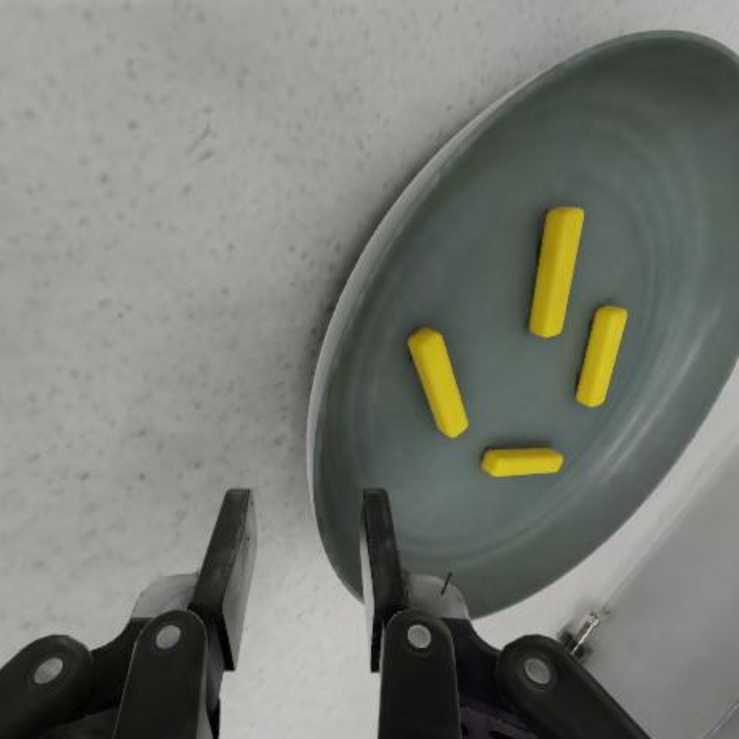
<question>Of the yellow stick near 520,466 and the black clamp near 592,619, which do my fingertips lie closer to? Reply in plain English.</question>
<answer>Nearer: the yellow stick</answer>
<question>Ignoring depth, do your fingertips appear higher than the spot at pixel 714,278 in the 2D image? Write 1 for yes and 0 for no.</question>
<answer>0.</answer>
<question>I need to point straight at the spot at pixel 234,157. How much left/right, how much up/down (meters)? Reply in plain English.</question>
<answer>0.021 m left and 0.089 m up in the end effector's frame.</answer>
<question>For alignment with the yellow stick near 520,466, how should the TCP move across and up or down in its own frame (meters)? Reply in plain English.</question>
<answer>The in-plane displacement from the gripper axis to the yellow stick near 520,466 amounts to 0.102 m right and 0.049 m down.</answer>
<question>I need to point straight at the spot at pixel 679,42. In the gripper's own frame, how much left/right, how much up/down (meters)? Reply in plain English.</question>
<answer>The alignment correction needed for the spot at pixel 679,42 in the end effector's frame is 0.111 m right and 0.120 m up.</answer>
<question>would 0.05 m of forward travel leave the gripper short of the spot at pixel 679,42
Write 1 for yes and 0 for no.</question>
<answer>1</answer>
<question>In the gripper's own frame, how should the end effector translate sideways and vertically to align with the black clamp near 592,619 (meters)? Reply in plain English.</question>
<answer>To center the black clamp near 592,619 on the tool axis, the gripper moves 0.217 m right and 0.240 m down.</answer>
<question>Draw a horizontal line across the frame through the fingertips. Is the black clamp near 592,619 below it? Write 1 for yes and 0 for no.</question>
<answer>1.</answer>
